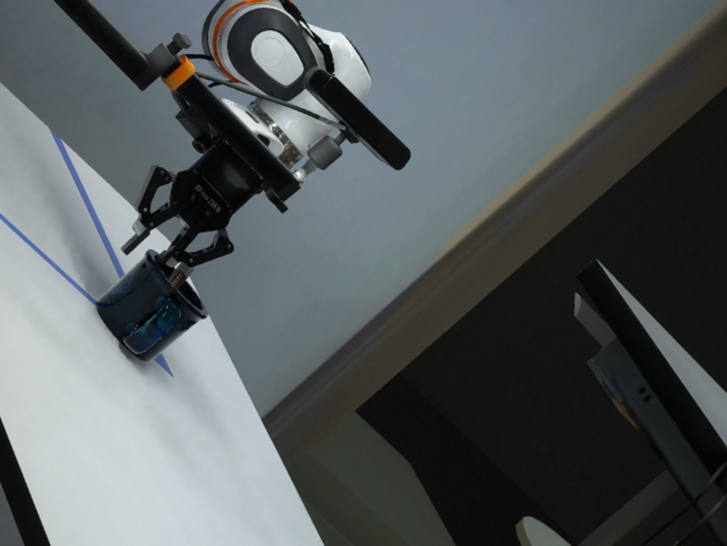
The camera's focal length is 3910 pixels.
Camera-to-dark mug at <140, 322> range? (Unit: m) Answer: 4.52m
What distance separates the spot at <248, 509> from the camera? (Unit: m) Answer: 4.45m
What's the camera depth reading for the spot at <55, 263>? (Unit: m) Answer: 4.55m
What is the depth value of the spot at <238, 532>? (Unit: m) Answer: 4.32m
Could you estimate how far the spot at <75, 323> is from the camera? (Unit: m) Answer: 4.40m
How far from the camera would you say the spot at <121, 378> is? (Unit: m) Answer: 4.39m
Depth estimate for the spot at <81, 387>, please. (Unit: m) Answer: 4.19m
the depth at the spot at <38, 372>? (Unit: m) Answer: 4.07m
